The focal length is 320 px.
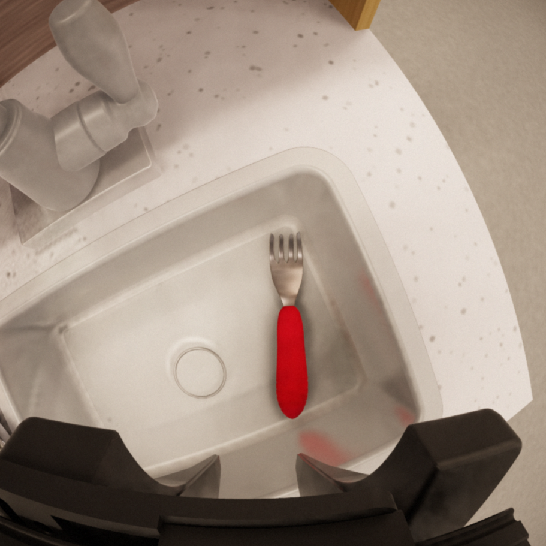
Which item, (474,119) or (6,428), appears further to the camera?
(474,119)

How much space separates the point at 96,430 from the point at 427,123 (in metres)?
0.208

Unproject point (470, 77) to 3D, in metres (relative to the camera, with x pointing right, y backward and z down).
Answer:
(0.695, -0.828, -0.694)

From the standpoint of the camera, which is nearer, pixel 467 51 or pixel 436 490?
pixel 436 490

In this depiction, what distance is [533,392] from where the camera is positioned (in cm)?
78.1

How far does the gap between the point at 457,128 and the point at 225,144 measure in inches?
38.13

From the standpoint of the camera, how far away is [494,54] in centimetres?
84.3

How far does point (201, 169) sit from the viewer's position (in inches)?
6.22

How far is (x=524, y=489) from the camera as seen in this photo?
762 mm

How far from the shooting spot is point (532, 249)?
803 mm

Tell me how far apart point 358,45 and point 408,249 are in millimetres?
135

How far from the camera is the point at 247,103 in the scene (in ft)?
0.527

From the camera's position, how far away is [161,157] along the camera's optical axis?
0.158m

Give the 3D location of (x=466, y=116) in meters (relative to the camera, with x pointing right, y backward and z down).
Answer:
(0.626, -0.817, -0.511)

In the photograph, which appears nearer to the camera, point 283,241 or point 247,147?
point 247,147

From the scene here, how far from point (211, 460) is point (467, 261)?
6.62 inches

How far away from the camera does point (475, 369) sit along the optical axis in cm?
15.7
